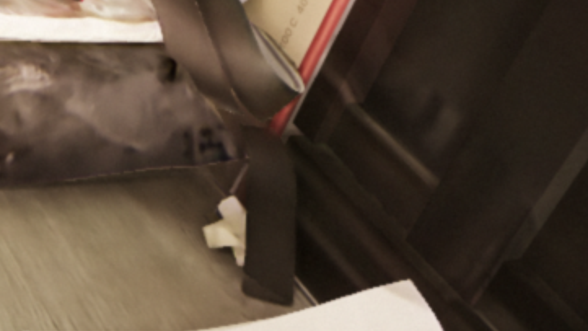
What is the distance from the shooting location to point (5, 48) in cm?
46.3

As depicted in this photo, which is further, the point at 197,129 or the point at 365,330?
the point at 197,129

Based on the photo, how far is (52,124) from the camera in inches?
20.30

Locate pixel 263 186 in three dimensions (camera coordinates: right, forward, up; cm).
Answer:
(-1.8, 58.2, -1.2)

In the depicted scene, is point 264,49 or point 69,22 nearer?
point 69,22

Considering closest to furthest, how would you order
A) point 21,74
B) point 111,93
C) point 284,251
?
point 21,74, point 111,93, point 284,251

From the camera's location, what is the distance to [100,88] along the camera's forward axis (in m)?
0.504

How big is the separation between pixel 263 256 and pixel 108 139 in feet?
0.345

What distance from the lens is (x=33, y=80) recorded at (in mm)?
479

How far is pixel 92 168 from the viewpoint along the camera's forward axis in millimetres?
556

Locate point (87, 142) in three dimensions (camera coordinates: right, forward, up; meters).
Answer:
(-0.110, 0.540, 0.012)

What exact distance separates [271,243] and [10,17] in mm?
196

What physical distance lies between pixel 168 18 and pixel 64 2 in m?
0.059

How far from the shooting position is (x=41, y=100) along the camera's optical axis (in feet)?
1.616

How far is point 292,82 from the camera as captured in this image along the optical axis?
1.865 ft

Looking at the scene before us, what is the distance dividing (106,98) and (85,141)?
0.125ft

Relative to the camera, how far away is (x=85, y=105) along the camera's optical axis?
20.03 inches
